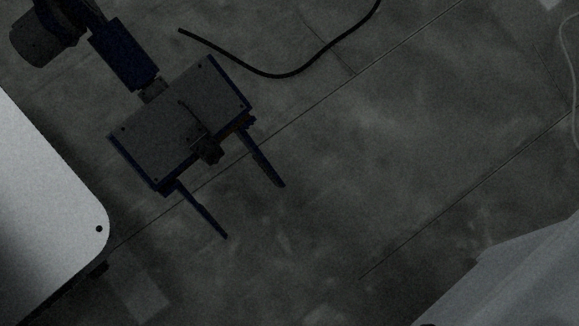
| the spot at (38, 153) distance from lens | 1.5 meters |
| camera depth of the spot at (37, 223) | 1.4 meters |
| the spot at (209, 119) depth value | 0.9 meters |
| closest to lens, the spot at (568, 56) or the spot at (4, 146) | The spot at (4, 146) |
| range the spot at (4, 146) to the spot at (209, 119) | 0.7 meters |
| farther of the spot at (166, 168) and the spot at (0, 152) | The spot at (0, 152) |
